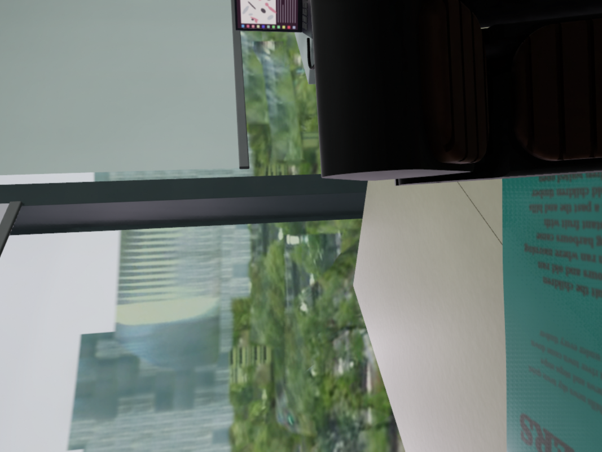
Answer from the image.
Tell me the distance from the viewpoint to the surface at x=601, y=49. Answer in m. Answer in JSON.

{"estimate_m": 0.059}

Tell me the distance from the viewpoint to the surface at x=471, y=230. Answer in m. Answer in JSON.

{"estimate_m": 0.404}

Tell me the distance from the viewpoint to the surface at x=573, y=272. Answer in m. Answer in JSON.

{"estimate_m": 0.199}

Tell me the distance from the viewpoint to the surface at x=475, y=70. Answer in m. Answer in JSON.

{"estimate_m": 0.054}

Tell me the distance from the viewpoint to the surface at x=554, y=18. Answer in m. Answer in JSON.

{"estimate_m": 0.062}

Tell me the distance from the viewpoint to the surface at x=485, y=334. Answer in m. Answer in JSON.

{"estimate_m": 0.389}

